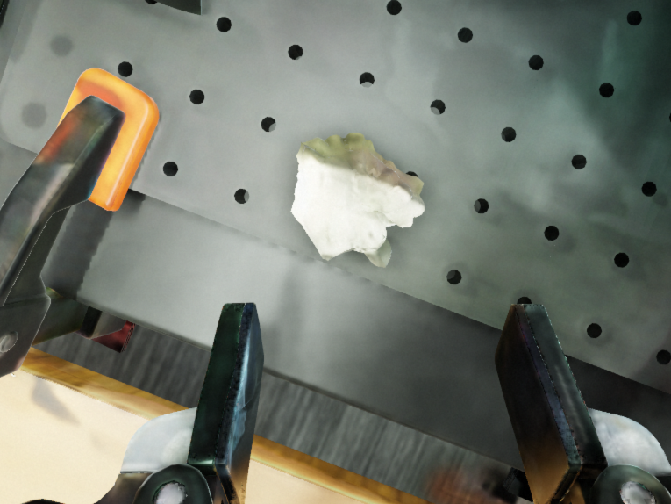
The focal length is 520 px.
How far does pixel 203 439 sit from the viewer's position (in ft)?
0.299

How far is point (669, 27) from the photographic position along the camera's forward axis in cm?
17.5

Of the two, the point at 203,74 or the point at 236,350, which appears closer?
the point at 236,350

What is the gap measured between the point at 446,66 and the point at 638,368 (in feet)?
0.396

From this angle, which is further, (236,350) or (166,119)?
(166,119)

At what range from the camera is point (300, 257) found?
18.9 cm

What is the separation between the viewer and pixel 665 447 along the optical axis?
191 mm

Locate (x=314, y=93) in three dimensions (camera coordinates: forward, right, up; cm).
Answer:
(17.4, -0.7, 5.3)

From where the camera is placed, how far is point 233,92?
0.174 meters

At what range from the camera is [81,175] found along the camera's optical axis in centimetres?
15.6

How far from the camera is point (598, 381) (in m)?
0.190

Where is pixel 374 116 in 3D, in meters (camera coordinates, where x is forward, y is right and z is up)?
(0.175, 0.013, 0.045)

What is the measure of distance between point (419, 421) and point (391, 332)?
0.034 metres

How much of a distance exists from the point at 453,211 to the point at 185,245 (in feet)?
0.312

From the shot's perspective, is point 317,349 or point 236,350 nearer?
point 236,350

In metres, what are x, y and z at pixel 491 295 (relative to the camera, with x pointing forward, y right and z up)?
(0.176, 0.053, -0.015)

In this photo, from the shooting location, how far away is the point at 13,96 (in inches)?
6.84

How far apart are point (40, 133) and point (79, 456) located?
11.4 centimetres

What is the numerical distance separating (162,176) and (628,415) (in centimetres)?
18.6

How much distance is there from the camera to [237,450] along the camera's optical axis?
0.096m
